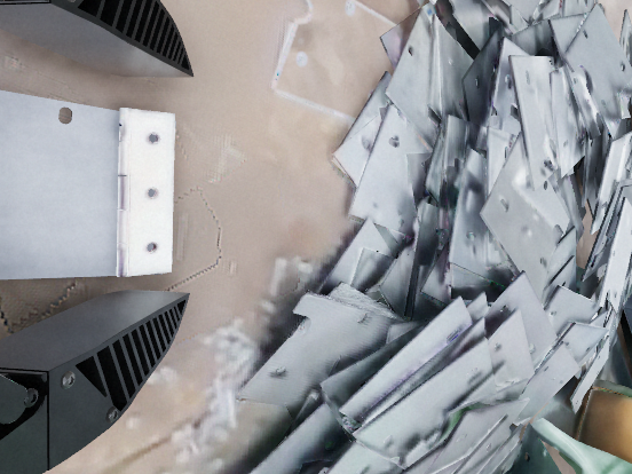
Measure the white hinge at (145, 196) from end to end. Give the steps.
Real size ≈ 5.8 cm
Opposite edges: (144, 274), (147, 110)
Apparent size = √((147 − 144)² + (274 − 110)²) = 164 px
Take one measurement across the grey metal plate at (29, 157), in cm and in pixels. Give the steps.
Real size ≈ 5.7 cm
Opposite edges: (33, 96), (33, 277)
Apparent size = 277 − 96 = 181 px
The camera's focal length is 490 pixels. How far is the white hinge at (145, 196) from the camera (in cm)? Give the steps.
Depth = focal length × real size ÷ apparent size = 490 × 5.8 ÷ 164 = 17.3 cm
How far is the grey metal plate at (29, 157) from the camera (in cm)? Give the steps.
Depth = focal length × real size ÷ apparent size = 490 × 5.7 ÷ 181 = 15.4 cm
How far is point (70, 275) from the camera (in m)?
0.161
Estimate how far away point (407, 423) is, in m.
0.209
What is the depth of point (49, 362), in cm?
11.0
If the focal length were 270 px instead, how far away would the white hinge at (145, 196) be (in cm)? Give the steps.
Depth = focal length × real size ÷ apparent size = 270 × 5.8 ÷ 164 = 9.5 cm
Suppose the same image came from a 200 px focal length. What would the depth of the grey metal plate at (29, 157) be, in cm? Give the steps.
Depth = focal length × real size ÷ apparent size = 200 × 5.7 ÷ 181 = 6.3 cm
